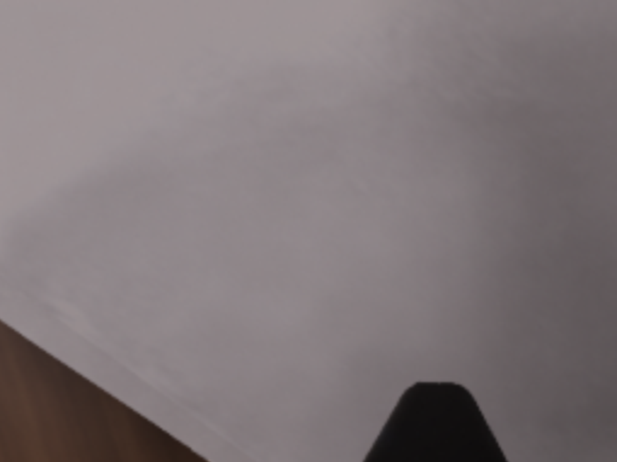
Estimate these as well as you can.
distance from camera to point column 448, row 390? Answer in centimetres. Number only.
11.1
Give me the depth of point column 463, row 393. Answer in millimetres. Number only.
111
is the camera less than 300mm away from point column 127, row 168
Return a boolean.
True
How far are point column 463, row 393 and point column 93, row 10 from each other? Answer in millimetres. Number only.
94
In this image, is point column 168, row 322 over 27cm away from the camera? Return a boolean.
False
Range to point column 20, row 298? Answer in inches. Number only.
7.6
